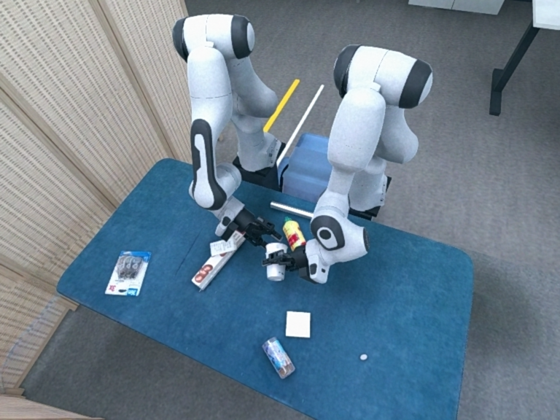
Input: Find the depth of the yellow bottle near x=299, y=238. (Unit: cm) Tell me briefly.
Output: Looks like 118.0 centimetres.
Input: i need the depth for the spot at x=35, y=295
(Unit: cm) Tell me briefly.
Output: About 163.9 centimetres from the camera.
Input: How far is the long white box near x=204, y=281 from where the picture was taken (cm)? Tell me briefly.
Output: It's about 113.9 centimetres away.
Input: Say which is nearer to the lens: the spot at x=55, y=267 or the clear jar near x=281, y=367. Tell me briefly.
Output: The clear jar near x=281, y=367 is nearer the lens.
Input: How far away from the viewer does the spot at x=266, y=176 sit (cm)? Tell me briefly.
Output: Approximately 147.2 centimetres.
Input: depth check: the spot at x=322, y=306 beyond the spot at x=337, y=409?
Output: yep
Input: Range to the spot at x=331, y=314 (cm)? Tell me briefly.
Output: The depth is 108.5 centimetres.
Input: what depth is the spot at x=436, y=337 at
(Unit: cm) Tell me briefly.
Output: 102.7 centimetres, roughly.
